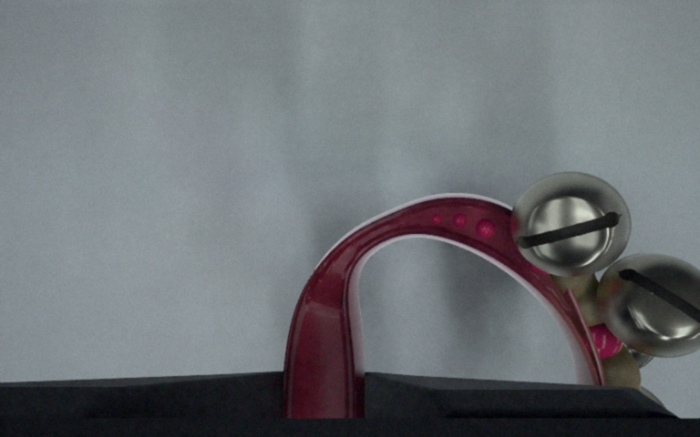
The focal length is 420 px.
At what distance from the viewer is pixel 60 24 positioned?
15.1 centimetres

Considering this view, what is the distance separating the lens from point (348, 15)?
0.15 m

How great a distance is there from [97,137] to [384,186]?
0.10m

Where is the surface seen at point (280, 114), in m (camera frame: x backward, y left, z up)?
(-0.151, 0.025, 0.037)

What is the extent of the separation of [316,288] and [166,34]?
0.372 feet

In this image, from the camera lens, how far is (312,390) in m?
0.10

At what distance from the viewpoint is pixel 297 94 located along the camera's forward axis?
0.15m

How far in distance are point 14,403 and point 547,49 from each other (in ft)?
0.55

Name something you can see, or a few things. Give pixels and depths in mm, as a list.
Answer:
- handbell (560, 212): 72 mm

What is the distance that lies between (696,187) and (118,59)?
211 millimetres

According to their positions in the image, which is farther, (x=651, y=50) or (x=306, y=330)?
(x=651, y=50)

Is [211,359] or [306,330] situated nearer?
[306,330]

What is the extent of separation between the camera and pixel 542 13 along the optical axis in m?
0.15

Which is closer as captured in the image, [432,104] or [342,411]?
[342,411]

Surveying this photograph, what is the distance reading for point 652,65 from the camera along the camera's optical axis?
0.488 feet

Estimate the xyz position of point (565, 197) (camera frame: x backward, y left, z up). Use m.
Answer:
(-0.072, -0.037, 0.004)

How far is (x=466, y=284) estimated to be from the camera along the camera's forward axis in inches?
6.00

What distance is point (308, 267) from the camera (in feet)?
0.50
